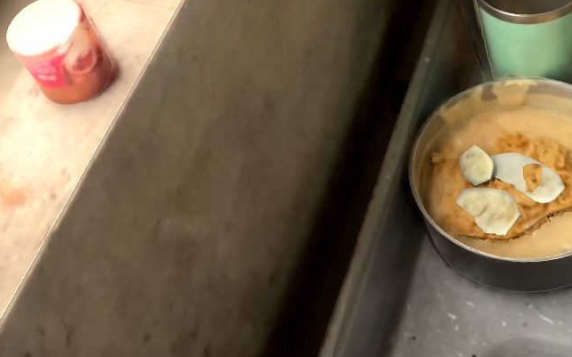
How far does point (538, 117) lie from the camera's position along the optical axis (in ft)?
2.360

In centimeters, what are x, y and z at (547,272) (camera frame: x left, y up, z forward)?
(-19.1, -6.9, 63.5)

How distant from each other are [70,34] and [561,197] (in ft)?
1.320

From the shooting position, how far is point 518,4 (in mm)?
739

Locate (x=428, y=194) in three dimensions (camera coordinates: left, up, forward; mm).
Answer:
(-115, -13, 705)

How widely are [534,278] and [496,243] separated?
0.128ft

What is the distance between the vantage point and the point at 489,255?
2.056ft

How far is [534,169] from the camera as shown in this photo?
0.674 metres

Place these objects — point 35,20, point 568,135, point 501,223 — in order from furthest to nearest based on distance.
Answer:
point 568,135 > point 501,223 > point 35,20

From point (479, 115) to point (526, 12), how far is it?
99 millimetres

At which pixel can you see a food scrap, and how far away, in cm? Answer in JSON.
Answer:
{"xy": [474, 159], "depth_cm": 69.3}

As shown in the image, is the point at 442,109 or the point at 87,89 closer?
the point at 87,89

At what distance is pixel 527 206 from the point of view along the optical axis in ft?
2.172

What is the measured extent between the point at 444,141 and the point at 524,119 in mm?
68

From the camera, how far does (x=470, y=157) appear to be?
69.7 cm

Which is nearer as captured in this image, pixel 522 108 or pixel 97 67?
pixel 97 67

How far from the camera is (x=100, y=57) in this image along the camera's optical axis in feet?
1.479

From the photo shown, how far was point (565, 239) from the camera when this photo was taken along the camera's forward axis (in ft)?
2.139
